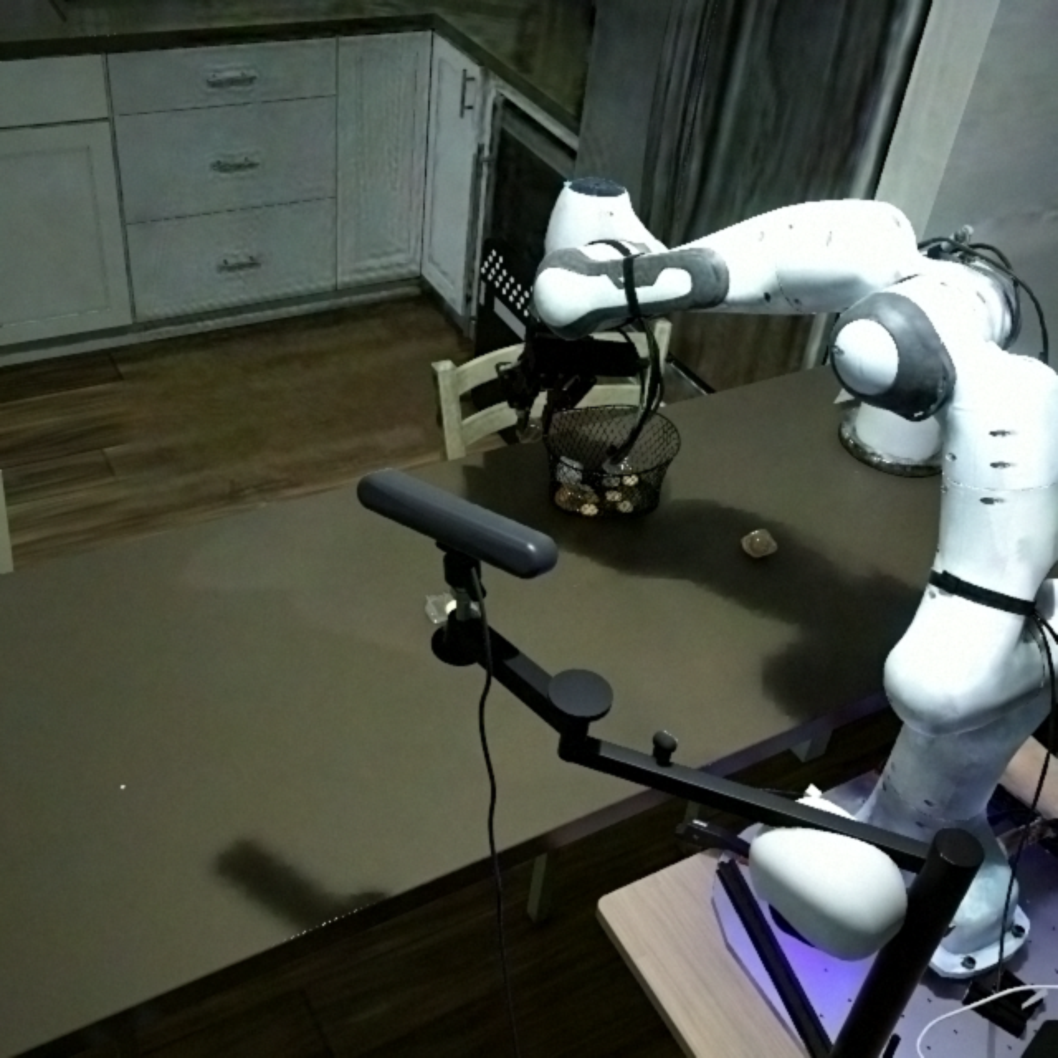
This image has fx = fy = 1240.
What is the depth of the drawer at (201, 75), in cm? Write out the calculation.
Real size ≈ 59.5 cm
Edges: (109, 83), (335, 64)
Size in pixels = √((335 − 109)² + (83 − 64)²) = 227 px
Distance = focal length × real size ÷ size in pixels = 1240 × 59.5 ÷ 227 = 325.0 cm
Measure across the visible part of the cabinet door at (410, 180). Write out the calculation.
Real size ≈ 74.8 cm
Edges: (410, 29), (410, 277)
Size in pixels = 277 − 29 = 248 px
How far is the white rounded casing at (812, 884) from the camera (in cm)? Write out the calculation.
Real size ≈ 11.3 cm
Edges: (749, 859), (904, 921)
Size in pixels = √((904 − 749)² + (921 − 859)²) = 167 px
Distance = focal length × real size ÷ size in pixels = 1240 × 11.3 ÷ 167 = 83.9 cm
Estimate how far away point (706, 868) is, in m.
1.46
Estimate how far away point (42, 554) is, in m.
2.93
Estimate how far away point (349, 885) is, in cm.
126.0
